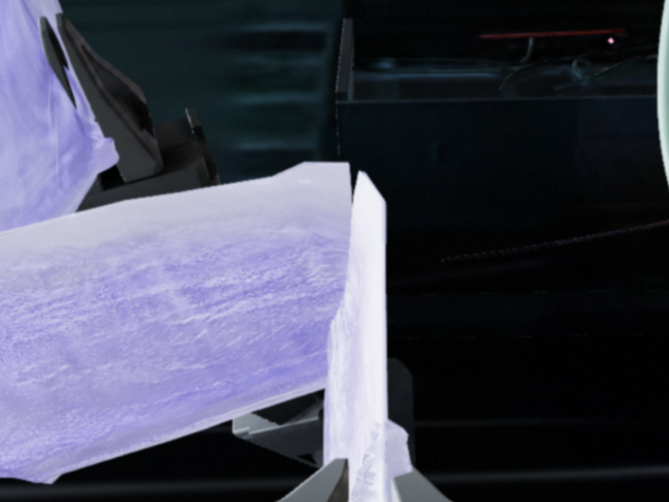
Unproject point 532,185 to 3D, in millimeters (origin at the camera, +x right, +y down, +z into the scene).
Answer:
(512, -169, 1782)

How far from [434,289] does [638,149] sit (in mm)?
625

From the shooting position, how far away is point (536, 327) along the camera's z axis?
5.483 ft

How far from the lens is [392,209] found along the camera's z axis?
5.974 feet

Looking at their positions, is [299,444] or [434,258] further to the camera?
[434,258]

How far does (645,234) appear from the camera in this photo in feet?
5.89

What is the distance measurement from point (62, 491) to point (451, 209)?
1.15 m

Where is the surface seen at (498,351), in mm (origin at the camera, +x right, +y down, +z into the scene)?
(436, 267, 1827)

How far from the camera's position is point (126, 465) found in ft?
5.57

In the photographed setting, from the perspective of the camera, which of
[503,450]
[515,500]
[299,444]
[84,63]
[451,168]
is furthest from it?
[451,168]

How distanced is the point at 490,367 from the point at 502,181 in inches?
19.20

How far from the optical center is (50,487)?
1.65m

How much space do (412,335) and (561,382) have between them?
41.6 cm

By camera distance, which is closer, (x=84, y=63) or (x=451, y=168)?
(x=84, y=63)

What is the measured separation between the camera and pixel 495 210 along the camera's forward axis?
1.80m

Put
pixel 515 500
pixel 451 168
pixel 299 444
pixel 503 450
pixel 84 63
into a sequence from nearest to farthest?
1. pixel 84 63
2. pixel 299 444
3. pixel 515 500
4. pixel 503 450
5. pixel 451 168

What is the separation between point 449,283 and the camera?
1855mm

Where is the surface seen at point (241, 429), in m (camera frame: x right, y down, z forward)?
(-0.080, 0.155, 0.608)

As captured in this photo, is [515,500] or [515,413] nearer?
[515,500]

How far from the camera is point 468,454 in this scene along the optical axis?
5.422ft

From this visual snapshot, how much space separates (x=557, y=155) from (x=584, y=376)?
0.57 meters

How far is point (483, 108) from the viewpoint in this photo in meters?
1.67

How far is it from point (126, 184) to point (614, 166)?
5.279 ft
